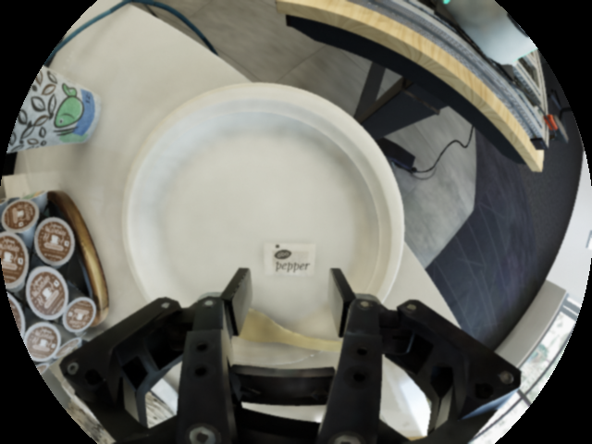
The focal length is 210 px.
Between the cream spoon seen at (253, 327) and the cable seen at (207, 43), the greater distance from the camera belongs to the cable.
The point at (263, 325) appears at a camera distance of 15.9 centimetres.
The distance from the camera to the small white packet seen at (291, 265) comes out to 15.1 centimetres.
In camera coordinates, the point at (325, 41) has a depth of 25.0 centimetres.
